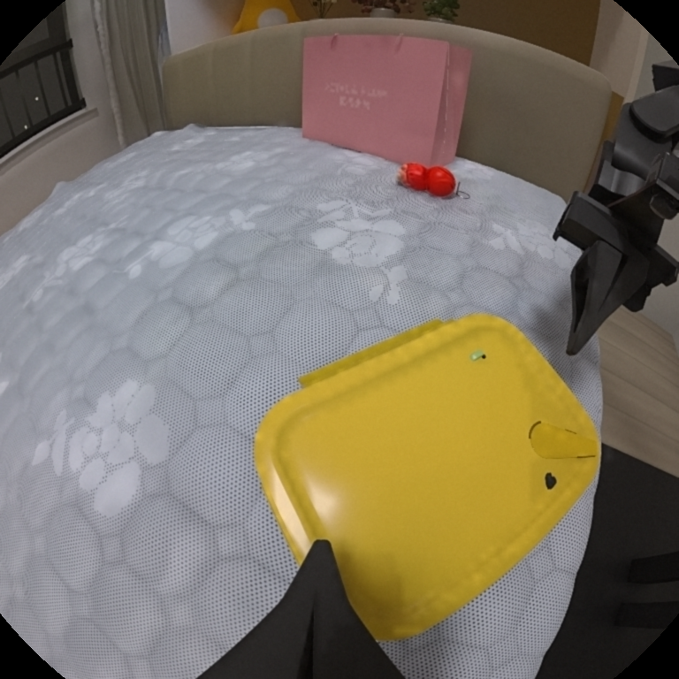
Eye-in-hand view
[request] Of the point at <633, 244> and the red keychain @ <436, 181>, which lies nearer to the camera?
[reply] The point at <633, 244>, I think.
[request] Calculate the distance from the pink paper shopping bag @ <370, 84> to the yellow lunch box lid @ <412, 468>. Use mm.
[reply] Best guess: 616 mm.
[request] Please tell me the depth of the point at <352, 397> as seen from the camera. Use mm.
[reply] It's 161 mm away.
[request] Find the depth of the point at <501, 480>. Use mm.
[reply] About 130 mm from the camera.
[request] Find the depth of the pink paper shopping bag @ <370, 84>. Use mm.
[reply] Around 422 mm.
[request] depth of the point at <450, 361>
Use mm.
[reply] It's roughly 175 mm from the lens.
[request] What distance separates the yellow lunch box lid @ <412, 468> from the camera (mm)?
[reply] I'd estimate 137 mm.
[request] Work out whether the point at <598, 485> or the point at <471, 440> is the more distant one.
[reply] The point at <598, 485>, it's more distant.
